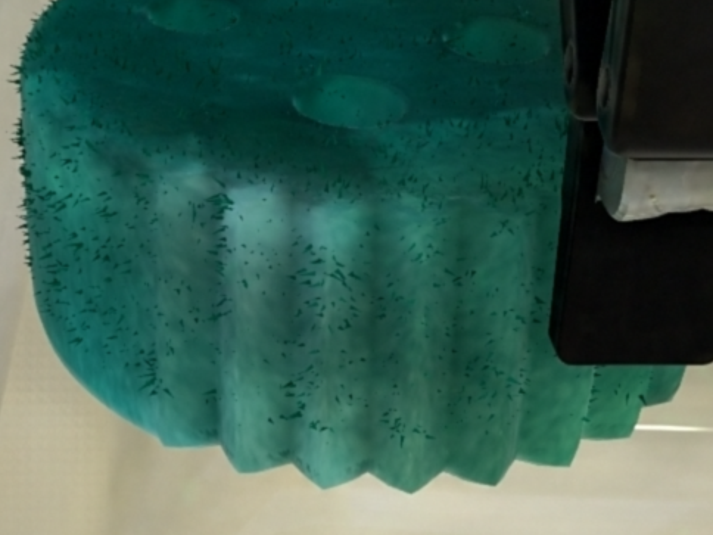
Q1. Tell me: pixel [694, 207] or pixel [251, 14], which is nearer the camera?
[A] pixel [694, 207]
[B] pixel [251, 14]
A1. [A]

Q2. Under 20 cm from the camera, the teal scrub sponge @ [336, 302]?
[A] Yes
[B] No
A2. [B]

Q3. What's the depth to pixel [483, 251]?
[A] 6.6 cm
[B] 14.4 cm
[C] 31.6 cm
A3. [C]

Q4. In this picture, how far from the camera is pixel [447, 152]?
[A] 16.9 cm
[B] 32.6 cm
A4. [B]

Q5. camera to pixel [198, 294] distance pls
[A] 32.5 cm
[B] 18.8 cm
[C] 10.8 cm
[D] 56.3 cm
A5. [A]

